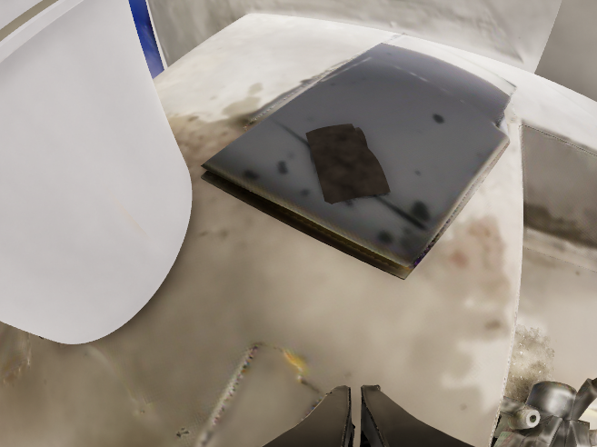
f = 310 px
In the end effector's own frame, reaching the small dark sandpaper located at <345, 163> takes a move of 0 centimeters left, 8 centimeters up and 10 centimeters forward.
Before approaching pixel <427, 287>, the arm must first move 4 centimeters right and 1 centimeter up.
Looking down the gripper's axis, the fingertips are behind the dark rectangular slab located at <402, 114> by 15 centimeters.
The approach depth from the fingertips to pixel <404, 390> is about 4 centimeters.
Depth aside, aligning with the dark rectangular slab needs a move of 4 centimeters right and 12 centimeters up.
For the fingertips to be even with pixel <427, 287>, the arm must advance 7 centimeters.
